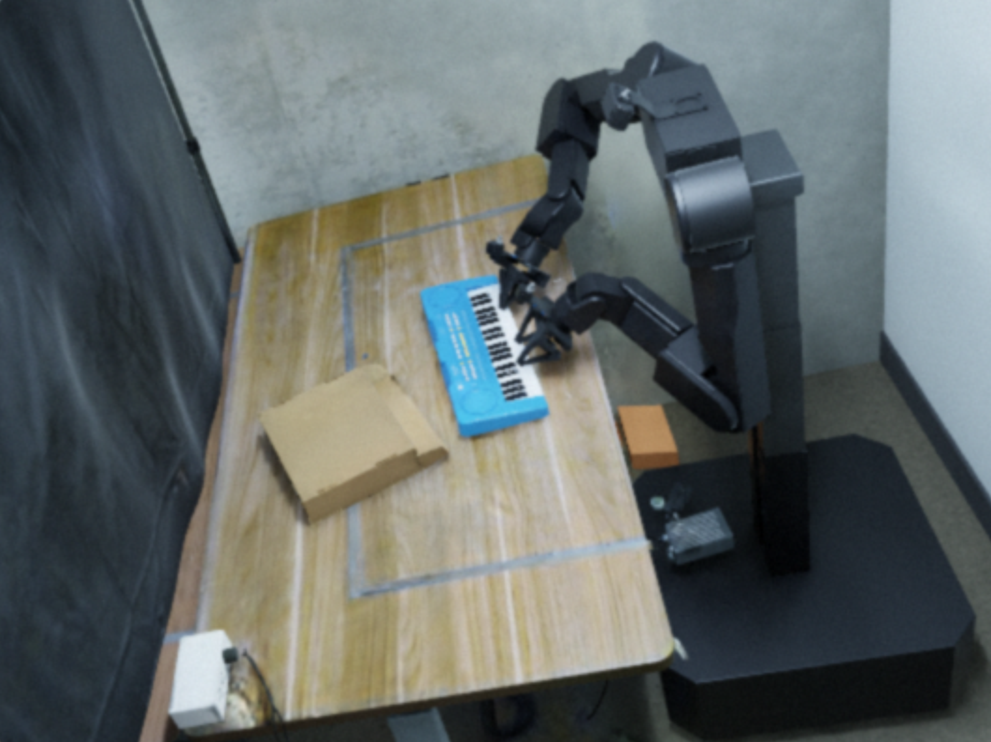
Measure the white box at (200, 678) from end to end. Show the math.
Actual size ≈ 14.7 cm
Endpoints: (195, 726), (206, 631)
Size in the image = √((206 - 195)² + (726 - 631)²) = 96 px
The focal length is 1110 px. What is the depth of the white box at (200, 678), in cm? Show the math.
Distance = focal length · actual size / size in the image = 1110 · 14.7 / 96 = 170.0 cm
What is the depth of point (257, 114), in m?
2.62
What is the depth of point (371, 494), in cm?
192.7
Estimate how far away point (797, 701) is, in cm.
223.0
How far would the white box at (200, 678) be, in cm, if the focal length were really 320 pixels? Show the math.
Distance = focal length · actual size / size in the image = 320 · 14.7 / 96 = 49.0 cm
